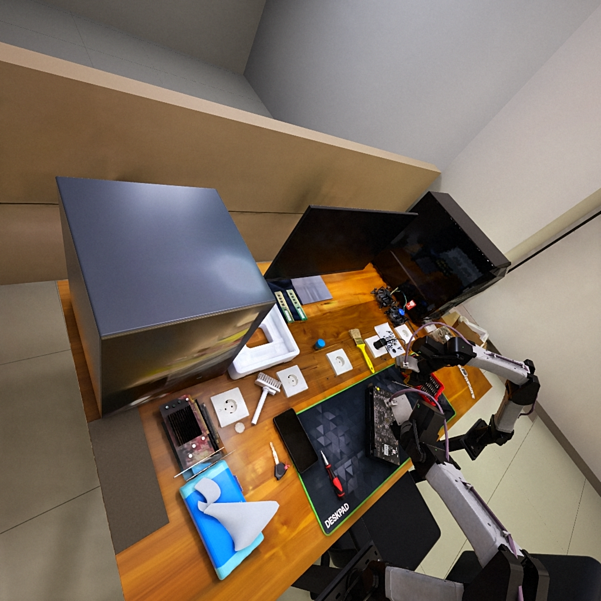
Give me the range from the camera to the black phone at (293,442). around 83.4 centimeters
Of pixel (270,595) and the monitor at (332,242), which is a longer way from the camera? the monitor at (332,242)
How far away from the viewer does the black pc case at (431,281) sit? around 135.2 centimeters
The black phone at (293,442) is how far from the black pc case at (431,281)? around 94.3 centimeters
